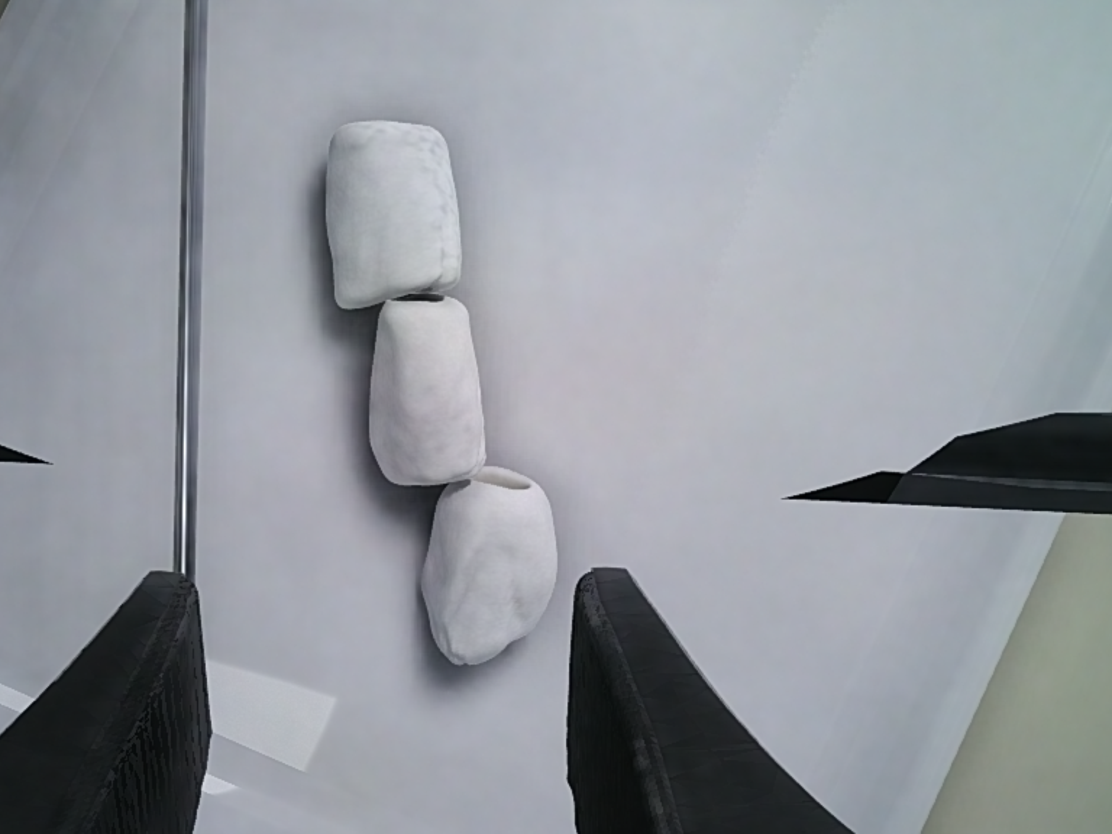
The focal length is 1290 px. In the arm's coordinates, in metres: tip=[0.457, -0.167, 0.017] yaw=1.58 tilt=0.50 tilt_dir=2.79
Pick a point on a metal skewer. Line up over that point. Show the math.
Metal skewer: at (193, 255)
Where the gripper would land: (321, 551)
Error right in the picture ≈ -0.021 m
Error up in the picture ≈ 0.042 m
Picture right, in the arm's axes = (cos(yaw), sin(yaw)) = (cos(1.58), sin(1.58)) = (-0.009, 1.000)
Picture up, in the arm's axes = (-sin(yaw), cos(yaw)) = (-1.000, -0.009)
Move = error right × picture right + error up × picture up = -0.021 × (-0.009, 1.000) + 0.042 × (-1.000, -0.009) = (-0.042, -0.021) m
Goal = tip + move = (0.457, -0.167) + (-0.042, -0.021) = (0.415, -0.188) m
Distance to move = √((-0.042)² + (-0.021)²) = 0.047 m
Already lined up (within 0.02 m)? 0.047 ≥ 0.02, so no
